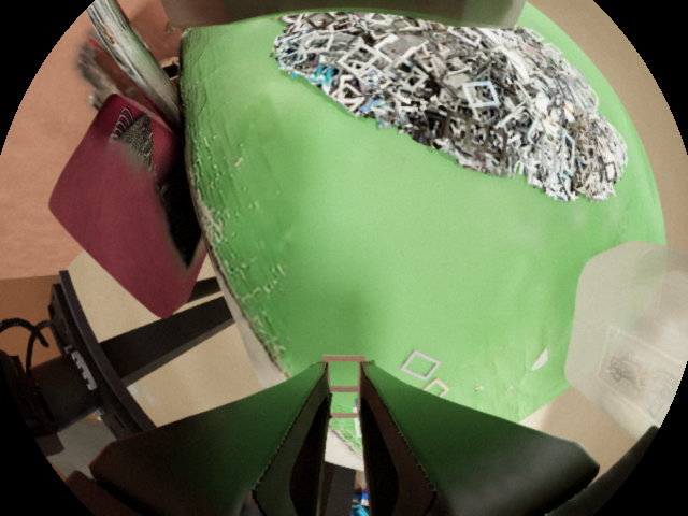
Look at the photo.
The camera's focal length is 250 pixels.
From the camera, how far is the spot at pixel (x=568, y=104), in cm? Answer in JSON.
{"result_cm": 9}
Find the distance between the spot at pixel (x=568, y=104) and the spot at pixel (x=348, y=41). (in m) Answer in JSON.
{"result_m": 0.15}
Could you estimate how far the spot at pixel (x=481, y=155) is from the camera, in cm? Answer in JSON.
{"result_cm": 11}
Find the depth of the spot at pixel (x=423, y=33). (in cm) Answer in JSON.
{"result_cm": 10}
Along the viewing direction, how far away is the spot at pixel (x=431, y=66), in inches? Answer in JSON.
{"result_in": 4}
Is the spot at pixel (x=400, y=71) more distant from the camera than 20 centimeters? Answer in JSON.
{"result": false}
